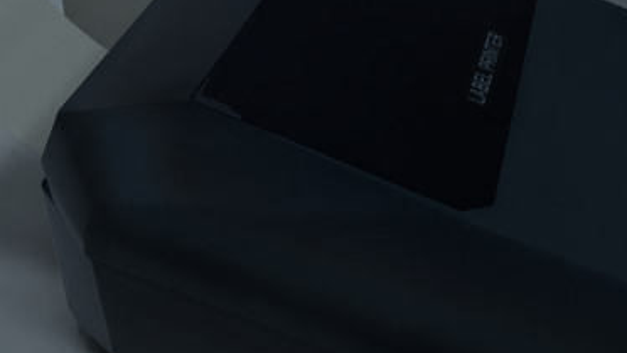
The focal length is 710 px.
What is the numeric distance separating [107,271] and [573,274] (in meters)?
0.127

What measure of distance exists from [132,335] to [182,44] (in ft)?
0.335

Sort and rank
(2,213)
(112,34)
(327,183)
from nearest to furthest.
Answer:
(327,183), (2,213), (112,34)

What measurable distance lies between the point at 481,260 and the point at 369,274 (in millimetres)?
27

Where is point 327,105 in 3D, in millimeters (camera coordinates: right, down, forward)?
(4, -17, 176)

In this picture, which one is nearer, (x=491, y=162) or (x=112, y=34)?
(x=491, y=162)

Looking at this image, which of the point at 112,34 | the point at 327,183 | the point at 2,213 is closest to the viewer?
the point at 327,183

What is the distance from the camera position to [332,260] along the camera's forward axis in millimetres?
172

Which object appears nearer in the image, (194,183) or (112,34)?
(194,183)

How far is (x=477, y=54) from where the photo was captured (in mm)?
200

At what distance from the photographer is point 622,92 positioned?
0.671 feet

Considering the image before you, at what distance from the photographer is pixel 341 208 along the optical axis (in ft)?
0.546

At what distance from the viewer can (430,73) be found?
192 mm

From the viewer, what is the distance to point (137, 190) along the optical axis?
0.177m

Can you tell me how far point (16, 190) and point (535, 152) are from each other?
9.30 inches

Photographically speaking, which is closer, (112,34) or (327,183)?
(327,183)

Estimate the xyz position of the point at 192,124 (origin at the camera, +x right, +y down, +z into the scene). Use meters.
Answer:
(-0.029, -0.013, 0.170)

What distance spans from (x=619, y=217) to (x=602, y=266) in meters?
0.017

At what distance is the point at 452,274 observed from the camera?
0.545 feet

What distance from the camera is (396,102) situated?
0.181 m

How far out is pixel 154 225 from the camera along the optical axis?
17.9cm

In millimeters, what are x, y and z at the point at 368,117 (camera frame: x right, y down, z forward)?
(14, -15, 176)

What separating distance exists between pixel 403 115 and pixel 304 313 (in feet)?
0.186
